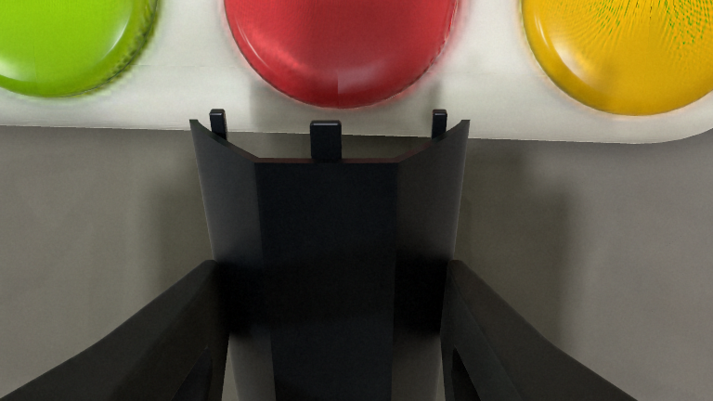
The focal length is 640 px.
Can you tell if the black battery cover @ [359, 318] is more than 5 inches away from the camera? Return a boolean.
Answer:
False
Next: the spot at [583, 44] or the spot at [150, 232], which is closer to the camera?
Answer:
The spot at [583, 44]
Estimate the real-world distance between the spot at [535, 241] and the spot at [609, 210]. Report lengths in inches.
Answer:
Roughly 0.8 inches
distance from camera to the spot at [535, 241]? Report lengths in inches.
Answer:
Roughly 6.5 inches
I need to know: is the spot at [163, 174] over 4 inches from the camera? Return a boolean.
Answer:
True
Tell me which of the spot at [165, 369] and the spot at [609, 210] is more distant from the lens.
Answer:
The spot at [609, 210]
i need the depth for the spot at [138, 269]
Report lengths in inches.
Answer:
Roughly 6.7 inches
